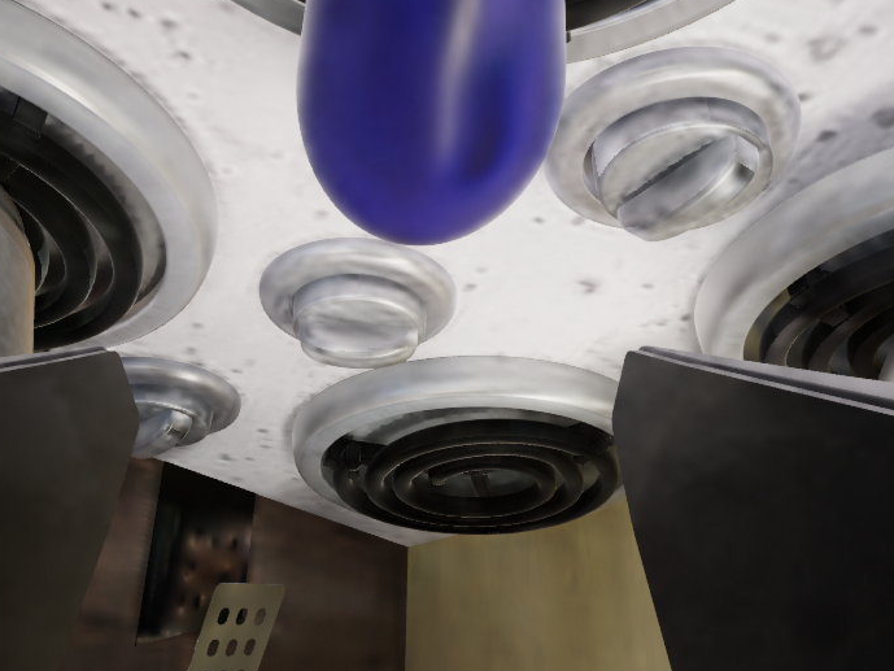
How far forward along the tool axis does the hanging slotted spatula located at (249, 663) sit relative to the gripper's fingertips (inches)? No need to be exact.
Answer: Roughly 3 in
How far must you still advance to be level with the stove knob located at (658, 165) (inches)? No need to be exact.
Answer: Roughly 4 in
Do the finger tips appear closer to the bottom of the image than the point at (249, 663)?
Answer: No
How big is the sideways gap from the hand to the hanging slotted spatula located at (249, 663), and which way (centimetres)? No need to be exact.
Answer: 5 cm to the left
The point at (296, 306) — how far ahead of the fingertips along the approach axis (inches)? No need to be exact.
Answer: Roughly 4 in
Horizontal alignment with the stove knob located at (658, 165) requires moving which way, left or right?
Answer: Right
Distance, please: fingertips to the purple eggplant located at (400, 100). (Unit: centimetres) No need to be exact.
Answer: Roughly 4 cm
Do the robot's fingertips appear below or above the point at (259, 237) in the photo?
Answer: Below
